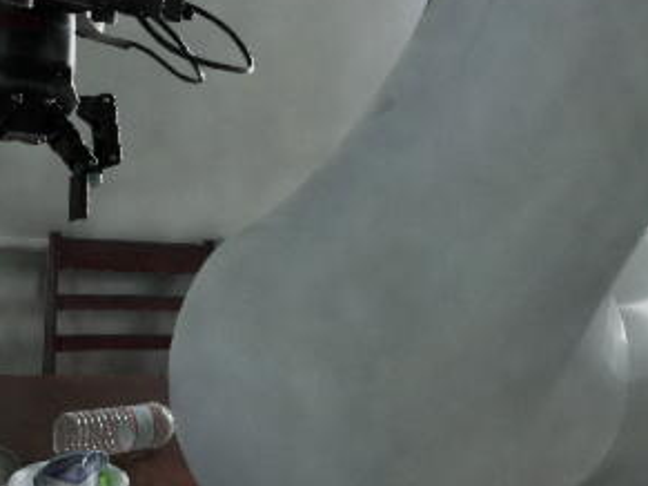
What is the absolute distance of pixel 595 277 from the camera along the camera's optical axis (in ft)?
0.748

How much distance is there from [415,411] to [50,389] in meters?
1.331

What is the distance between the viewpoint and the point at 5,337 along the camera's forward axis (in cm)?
201.8

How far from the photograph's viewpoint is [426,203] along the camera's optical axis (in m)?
0.224

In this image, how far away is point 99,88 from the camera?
6.567ft

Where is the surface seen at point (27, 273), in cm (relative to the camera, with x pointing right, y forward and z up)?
(-73.1, 201.3, -7.0)

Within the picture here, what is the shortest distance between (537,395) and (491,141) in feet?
0.232

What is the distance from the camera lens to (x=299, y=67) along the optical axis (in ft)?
7.125

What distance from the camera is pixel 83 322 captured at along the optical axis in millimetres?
2077

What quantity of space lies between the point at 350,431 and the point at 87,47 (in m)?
1.944

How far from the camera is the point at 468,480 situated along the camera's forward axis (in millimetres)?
224

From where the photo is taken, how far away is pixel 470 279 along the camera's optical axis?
0.217 m

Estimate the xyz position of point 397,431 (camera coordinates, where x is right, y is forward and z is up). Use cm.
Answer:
(1.8, 20.5, -4.6)

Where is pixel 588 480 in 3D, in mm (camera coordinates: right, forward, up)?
(91, 291, -81)

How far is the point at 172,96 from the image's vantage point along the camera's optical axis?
206.7 cm
